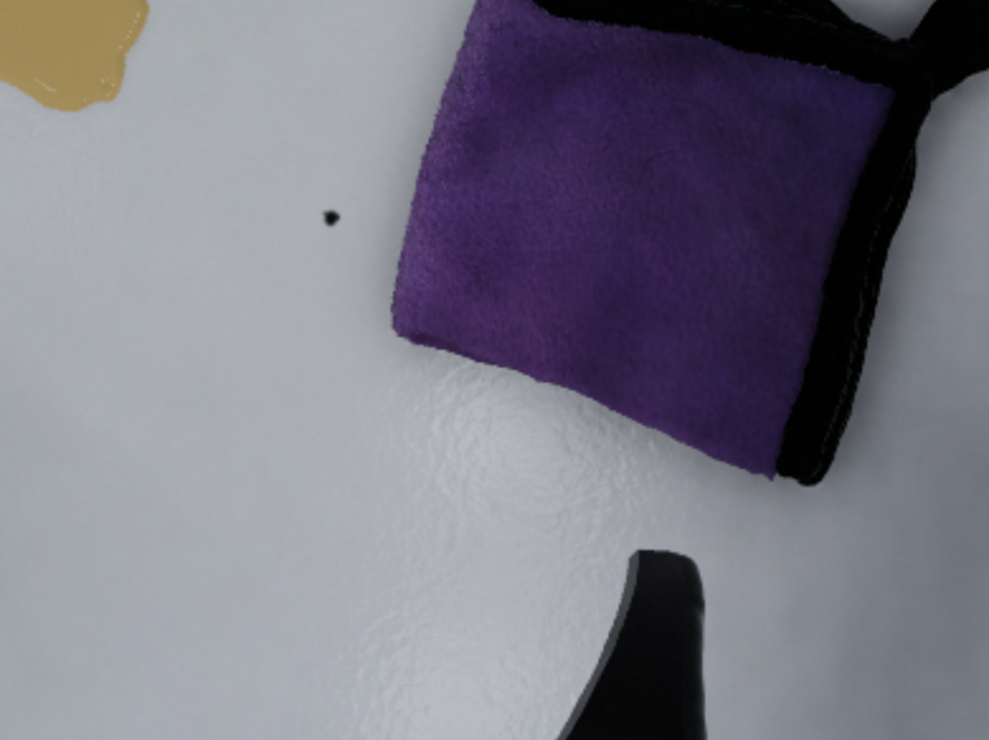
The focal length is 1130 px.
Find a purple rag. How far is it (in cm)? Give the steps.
Pixel: (650, 150)
Endpoints: (456, 53), (899, 225)
Size in the image = sqrt((899 - 456)^2 + (225 - 53)^2) = 475 px
True size: about 11.3 cm
Distance = focal length * true size / size in the image = 1130 * 11.3 / 475 = 26.9 cm
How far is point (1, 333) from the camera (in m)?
0.295
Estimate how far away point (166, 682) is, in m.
0.291
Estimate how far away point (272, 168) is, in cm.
28.9
